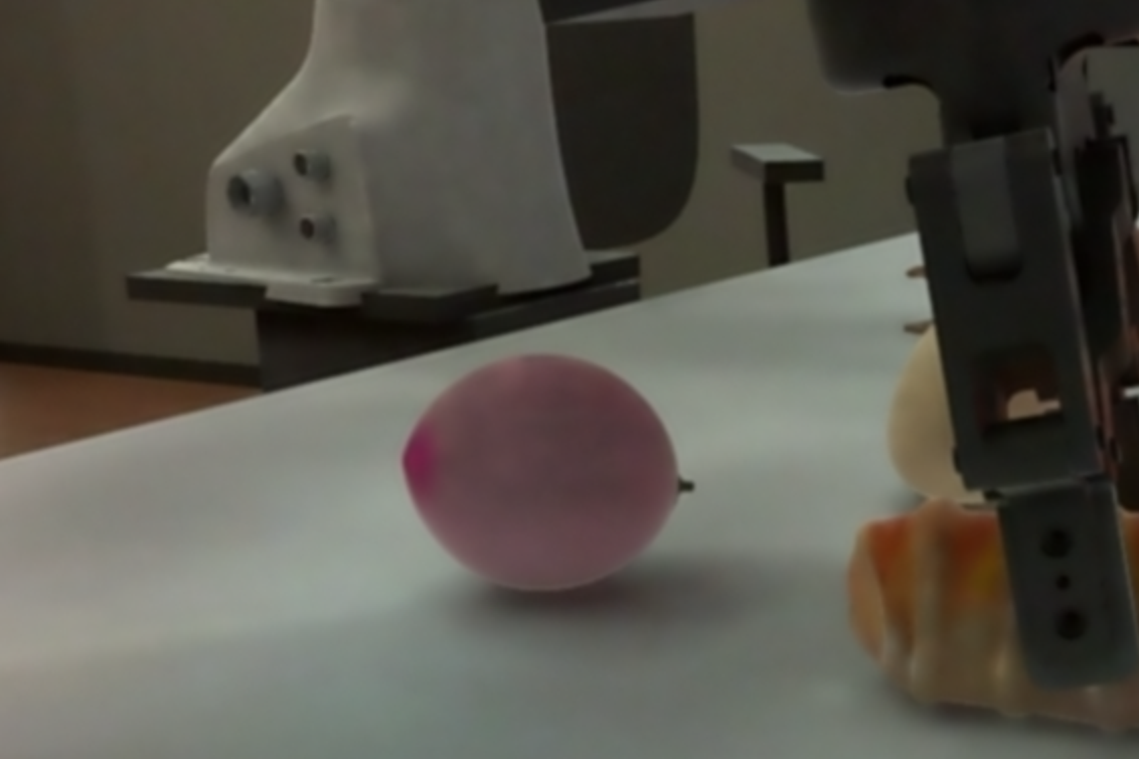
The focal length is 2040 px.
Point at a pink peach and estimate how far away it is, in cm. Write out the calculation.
Position in the image: (487, 445)
Edges: (452, 382), (631, 561)
Apparent span = √((631 - 452)² + (561 - 382)²) = 253 px
Physical span ≈ 6.2 cm
Distance = focal length × physical span / apparent span = 2040 × 6.2 / 253 = 50.0 cm
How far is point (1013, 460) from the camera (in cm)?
35.4
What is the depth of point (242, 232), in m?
1.040
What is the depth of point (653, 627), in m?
0.487
